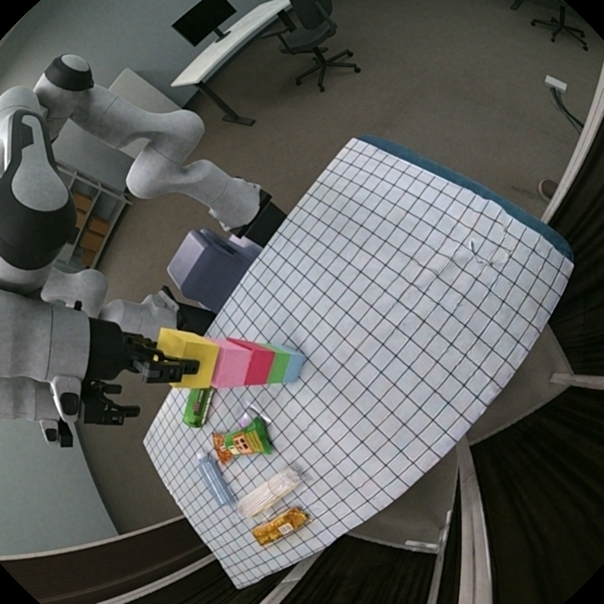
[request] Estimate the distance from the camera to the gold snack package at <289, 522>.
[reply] I'd say 52.5cm.
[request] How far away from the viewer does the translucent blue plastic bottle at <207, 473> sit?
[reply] Approximately 66.4cm.
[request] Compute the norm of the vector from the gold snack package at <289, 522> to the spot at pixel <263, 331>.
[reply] Just about 51.4cm.
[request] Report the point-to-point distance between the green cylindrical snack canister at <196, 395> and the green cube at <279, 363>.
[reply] The distance is about 33.1cm.
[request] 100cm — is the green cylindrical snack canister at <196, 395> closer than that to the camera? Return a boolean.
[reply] true
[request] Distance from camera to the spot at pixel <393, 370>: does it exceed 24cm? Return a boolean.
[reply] true
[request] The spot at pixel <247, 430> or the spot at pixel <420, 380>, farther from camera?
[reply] the spot at pixel <247, 430>
